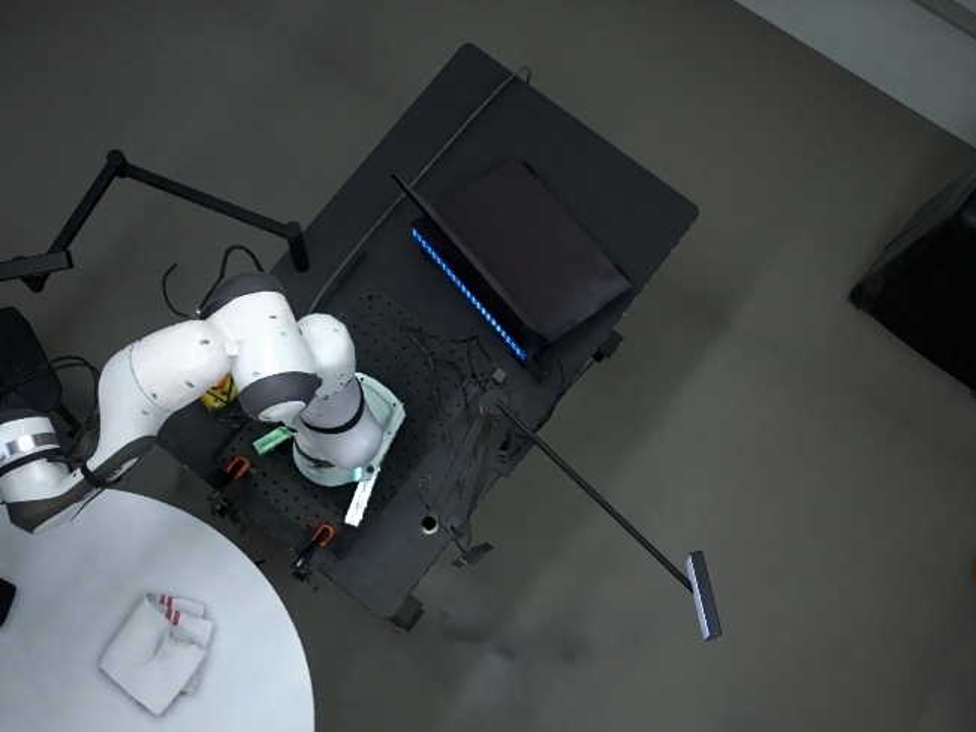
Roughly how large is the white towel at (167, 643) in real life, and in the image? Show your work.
Physical span: about 20.1 cm
Edges: (131, 694), (198, 603)
Span in the image = sqrt((198 - 131)^2 + (694 - 603)^2) = 113 px
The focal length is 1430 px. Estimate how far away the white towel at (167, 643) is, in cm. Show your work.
Distance from the camera = focal length * physical span / span in the image = 1430 * 20.1 / 113 = 254.4 cm
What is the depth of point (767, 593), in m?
3.55
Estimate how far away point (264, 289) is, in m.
2.01
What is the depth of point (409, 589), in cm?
267.0
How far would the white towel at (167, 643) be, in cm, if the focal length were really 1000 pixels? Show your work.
Distance from the camera = focal length * physical span / span in the image = 1000 * 20.1 / 113 = 177.9 cm
